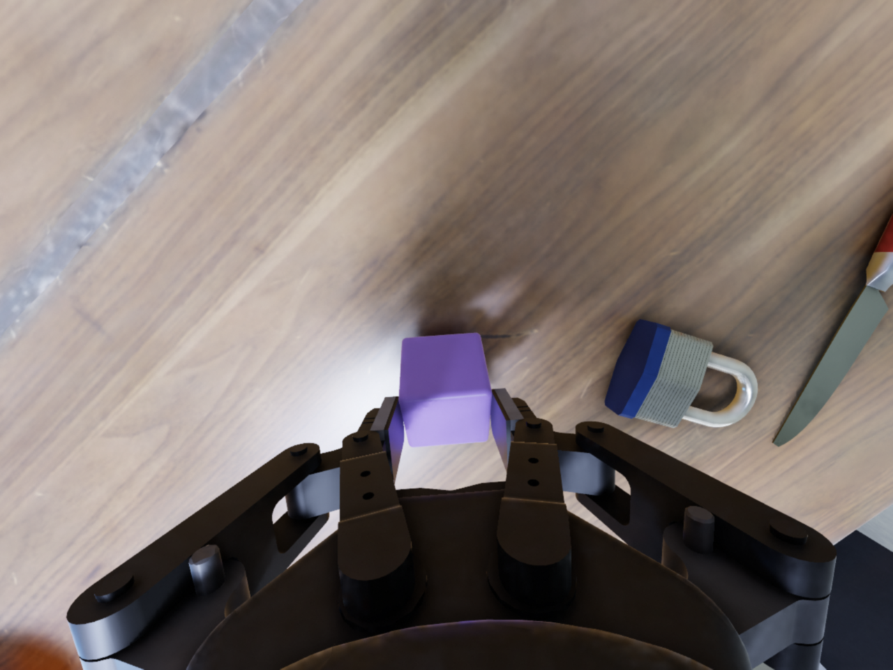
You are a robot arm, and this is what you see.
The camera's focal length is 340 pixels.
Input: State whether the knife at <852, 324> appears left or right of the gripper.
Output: right
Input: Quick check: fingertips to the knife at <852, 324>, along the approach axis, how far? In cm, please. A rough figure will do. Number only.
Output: 5
